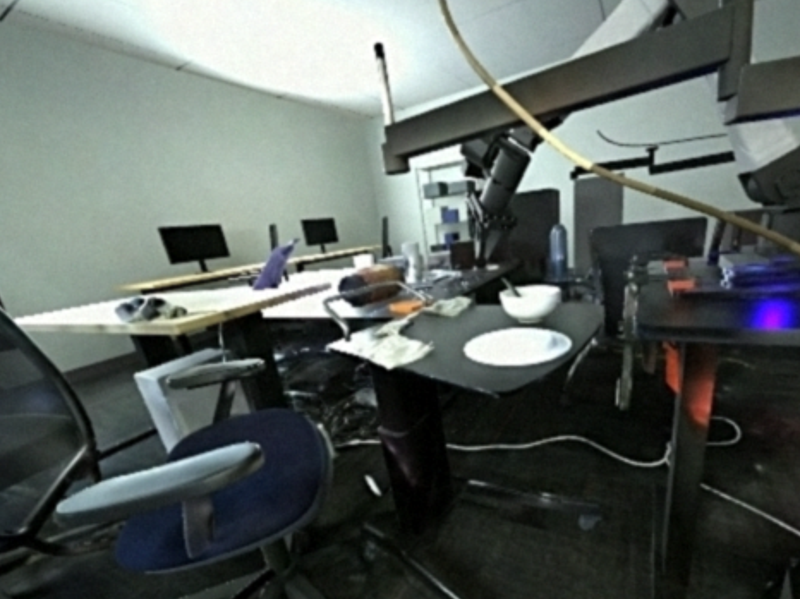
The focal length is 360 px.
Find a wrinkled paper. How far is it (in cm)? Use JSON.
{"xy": [397, 350], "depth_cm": 69.2}
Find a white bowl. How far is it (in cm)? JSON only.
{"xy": [531, 304], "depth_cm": 73.7}
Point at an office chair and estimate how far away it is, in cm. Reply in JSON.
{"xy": [227, 479], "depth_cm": 50.5}
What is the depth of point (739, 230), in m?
1.86
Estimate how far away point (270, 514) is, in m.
0.60
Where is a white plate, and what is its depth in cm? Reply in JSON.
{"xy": [538, 345], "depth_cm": 60.6}
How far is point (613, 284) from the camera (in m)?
2.17
